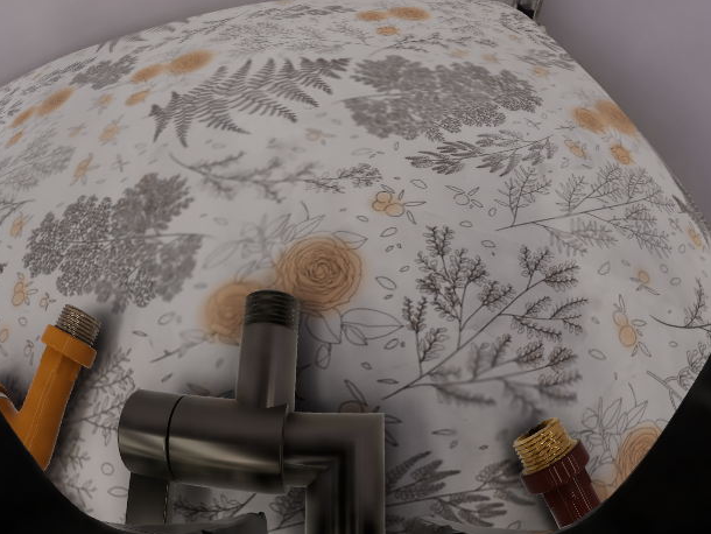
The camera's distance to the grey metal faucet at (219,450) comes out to 10.3 centimeters.
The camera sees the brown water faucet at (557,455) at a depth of 11.0 centimeters.
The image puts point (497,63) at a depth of 27.6 centimeters.
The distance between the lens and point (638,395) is 14.1 centimeters.
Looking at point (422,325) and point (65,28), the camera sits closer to point (422,325).
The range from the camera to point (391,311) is 16.3 centimeters.
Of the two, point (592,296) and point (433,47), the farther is point (433,47).
